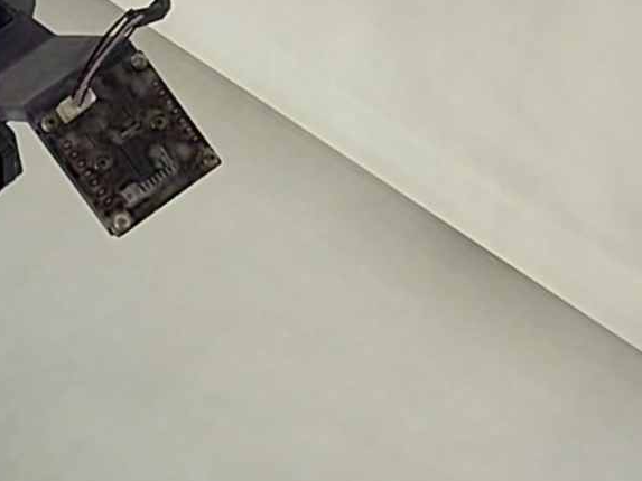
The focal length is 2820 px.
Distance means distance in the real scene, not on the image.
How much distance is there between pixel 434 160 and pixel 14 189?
0.140m

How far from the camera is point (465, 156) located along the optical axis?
93.3cm

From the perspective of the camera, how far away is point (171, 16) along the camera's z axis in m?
0.990

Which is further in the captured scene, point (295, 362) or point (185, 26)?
point (185, 26)

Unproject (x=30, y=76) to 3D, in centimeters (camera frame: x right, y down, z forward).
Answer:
(-6.7, -3.8, 65.6)

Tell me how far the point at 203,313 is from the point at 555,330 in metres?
0.117

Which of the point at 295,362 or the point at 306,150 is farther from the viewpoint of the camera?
the point at 306,150

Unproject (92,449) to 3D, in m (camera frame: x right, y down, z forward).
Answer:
(-0.069, 0.063, 0.858)

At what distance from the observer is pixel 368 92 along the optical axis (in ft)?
3.107

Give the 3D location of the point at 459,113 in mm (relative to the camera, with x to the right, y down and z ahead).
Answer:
(46, -42, 925)

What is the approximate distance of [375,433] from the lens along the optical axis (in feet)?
2.893

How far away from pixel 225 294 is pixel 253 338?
0.020 meters

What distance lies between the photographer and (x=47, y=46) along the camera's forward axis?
67.2 cm

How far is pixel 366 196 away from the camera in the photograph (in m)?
0.958

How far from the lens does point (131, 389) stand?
0.877 m

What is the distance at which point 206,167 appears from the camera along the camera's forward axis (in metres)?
0.651

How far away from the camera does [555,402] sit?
0.905 meters

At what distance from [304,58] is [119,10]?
0.271ft

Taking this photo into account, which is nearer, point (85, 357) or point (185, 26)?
point (85, 357)

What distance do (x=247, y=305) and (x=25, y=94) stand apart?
275 mm

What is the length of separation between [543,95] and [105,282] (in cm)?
15.3
